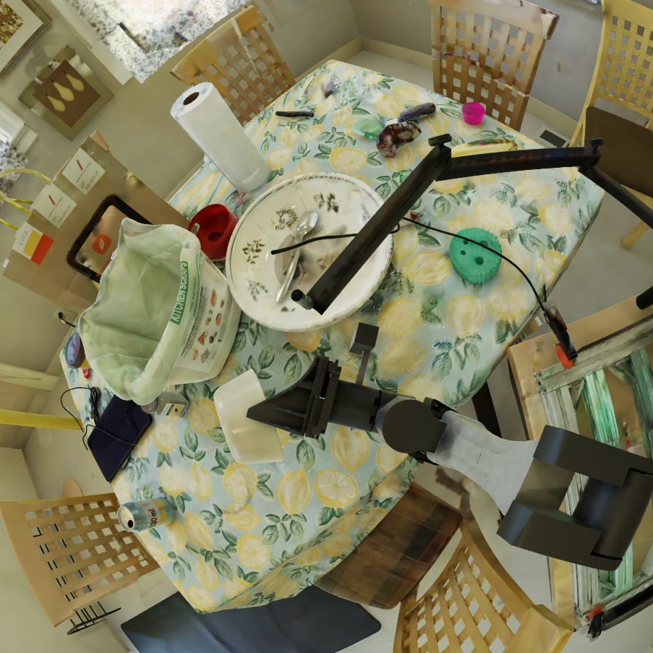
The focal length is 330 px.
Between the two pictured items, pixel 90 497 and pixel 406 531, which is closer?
pixel 406 531

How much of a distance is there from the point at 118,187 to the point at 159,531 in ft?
2.538

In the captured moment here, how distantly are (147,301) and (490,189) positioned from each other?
28.29 inches

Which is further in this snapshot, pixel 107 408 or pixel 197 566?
pixel 107 408

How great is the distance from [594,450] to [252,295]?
58.6 centimetres

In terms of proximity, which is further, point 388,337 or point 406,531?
point 406,531

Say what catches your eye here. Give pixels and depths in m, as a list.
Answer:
- wooden chair (395, 530): 0.736 m
- paper bag (92, 204): 0.545 m
- bowl (262, 449): 0.413 m
- compost bin (189, 312): 0.468 m

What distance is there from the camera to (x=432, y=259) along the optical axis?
0.585 metres

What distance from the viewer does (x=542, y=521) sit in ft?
0.546

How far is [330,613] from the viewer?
3.547 ft

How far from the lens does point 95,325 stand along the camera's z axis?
48.4cm

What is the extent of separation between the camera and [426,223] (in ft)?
1.988

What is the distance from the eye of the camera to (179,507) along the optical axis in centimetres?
61.0

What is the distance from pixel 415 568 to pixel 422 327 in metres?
0.656

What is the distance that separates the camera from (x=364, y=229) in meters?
0.351

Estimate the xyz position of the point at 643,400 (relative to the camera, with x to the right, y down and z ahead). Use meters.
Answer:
(0.536, 0.134, 0.372)

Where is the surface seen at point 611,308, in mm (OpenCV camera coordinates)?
(525, -28, 454)

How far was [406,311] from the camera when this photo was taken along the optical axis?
1.894 feet
